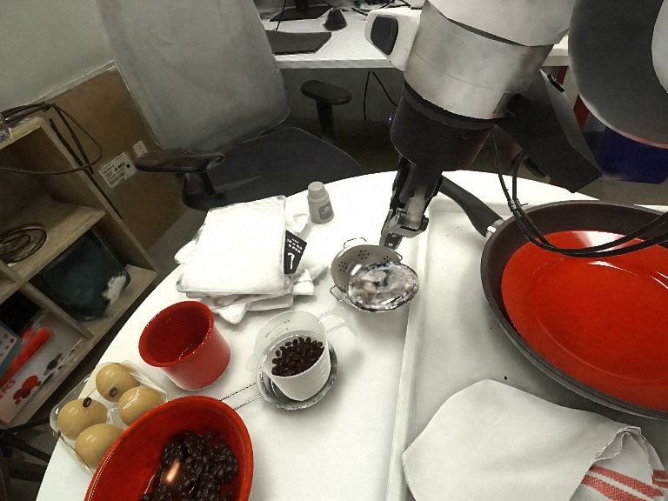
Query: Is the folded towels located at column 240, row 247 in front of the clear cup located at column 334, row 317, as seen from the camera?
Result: no
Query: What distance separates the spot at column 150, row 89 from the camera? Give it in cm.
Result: 110.5 cm
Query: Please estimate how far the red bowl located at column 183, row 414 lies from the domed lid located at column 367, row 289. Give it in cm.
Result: 25.6 cm
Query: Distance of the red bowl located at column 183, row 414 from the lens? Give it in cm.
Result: 39.5 cm
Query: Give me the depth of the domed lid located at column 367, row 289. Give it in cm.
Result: 45.2 cm
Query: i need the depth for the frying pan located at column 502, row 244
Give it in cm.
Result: 51.1 cm
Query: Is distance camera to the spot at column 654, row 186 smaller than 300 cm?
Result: yes
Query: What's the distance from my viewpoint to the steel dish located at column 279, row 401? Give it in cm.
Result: 40.6 cm
